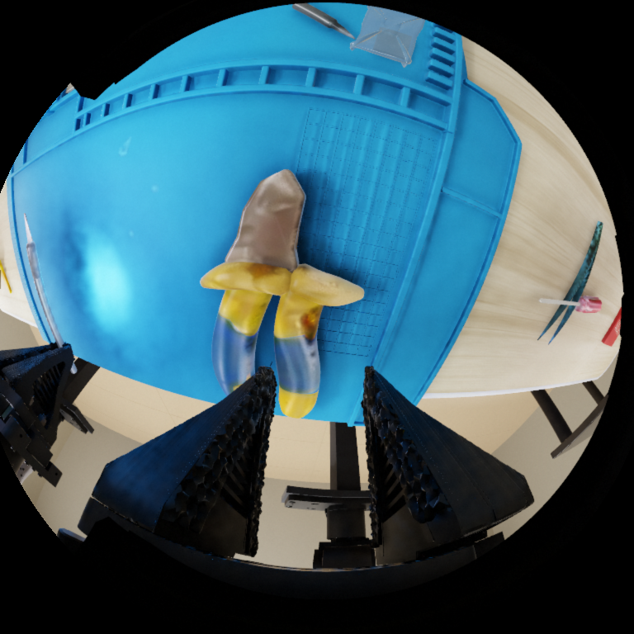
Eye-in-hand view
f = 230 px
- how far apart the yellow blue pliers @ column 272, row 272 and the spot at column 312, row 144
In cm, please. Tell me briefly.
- About 6.0 cm.
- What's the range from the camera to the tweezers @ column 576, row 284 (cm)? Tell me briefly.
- Roughly 10.5 cm from the viewpoint.
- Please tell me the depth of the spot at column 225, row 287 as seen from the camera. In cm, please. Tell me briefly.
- Maybe 9.9 cm.
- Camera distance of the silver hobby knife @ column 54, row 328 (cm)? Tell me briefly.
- 9.6 cm or so.
